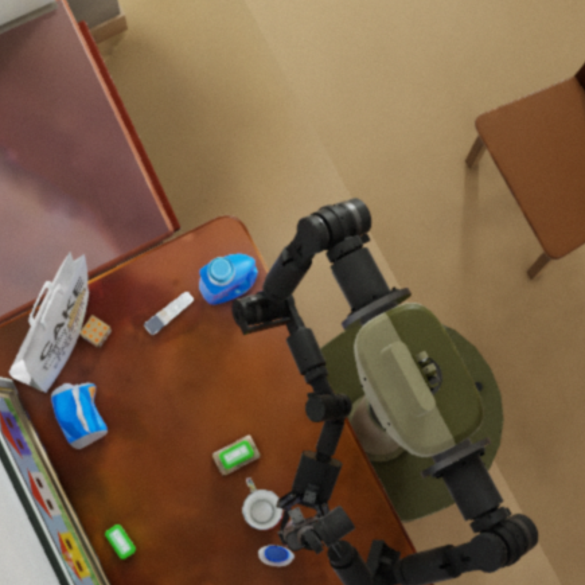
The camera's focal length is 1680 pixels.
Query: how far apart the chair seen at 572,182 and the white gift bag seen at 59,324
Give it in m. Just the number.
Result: 1.55
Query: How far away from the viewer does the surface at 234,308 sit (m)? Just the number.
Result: 3.91
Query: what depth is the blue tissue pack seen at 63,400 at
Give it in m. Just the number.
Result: 4.11
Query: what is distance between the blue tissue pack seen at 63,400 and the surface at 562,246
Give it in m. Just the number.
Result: 1.46
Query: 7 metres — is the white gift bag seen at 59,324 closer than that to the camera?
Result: yes
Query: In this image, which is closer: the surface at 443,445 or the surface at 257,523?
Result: surface at 443,445
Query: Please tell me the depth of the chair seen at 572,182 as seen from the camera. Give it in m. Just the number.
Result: 4.69
